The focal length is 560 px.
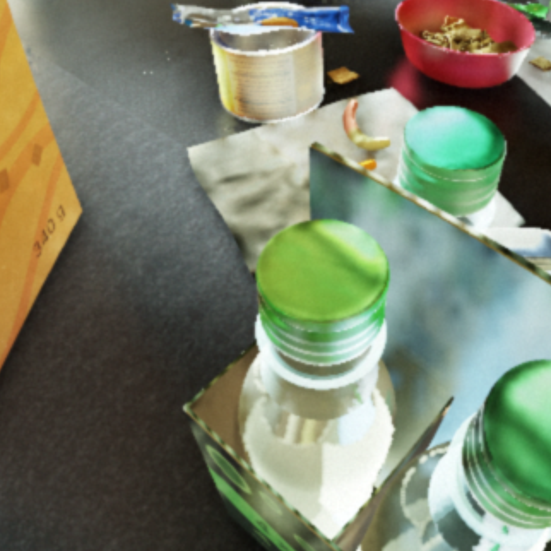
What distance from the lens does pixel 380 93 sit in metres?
0.421

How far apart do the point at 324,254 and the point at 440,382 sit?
61 mm

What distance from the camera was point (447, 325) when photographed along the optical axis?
130 mm

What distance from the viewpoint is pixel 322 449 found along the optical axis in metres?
0.133

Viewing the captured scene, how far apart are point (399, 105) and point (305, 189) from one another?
119 mm

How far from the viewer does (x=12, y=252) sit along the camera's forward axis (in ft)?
0.938

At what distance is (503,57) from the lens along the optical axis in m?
0.380

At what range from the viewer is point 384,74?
17.44 inches

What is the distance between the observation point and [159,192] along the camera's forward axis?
1.215 ft

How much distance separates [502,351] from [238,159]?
290mm

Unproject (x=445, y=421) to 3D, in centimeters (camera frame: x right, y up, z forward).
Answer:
(5.1, -4.3, 15.7)

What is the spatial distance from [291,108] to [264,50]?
5.0cm

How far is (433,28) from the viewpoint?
0.470m

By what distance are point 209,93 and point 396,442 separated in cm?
34.1

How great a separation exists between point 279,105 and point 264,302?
1.040 ft

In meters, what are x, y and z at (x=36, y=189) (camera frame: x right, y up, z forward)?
(-0.138, 0.050, 0.300)

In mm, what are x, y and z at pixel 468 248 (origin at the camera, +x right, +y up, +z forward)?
(39, 5, 110)

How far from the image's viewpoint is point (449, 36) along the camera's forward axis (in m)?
0.422
